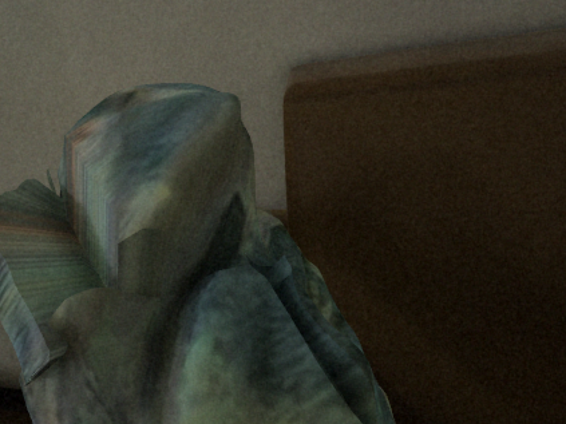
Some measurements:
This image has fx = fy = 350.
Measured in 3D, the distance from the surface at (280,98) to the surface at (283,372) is 38.7 cm.
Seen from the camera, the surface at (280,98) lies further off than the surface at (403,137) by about 13.2 cm.
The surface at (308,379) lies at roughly 9.5 cm from the camera.
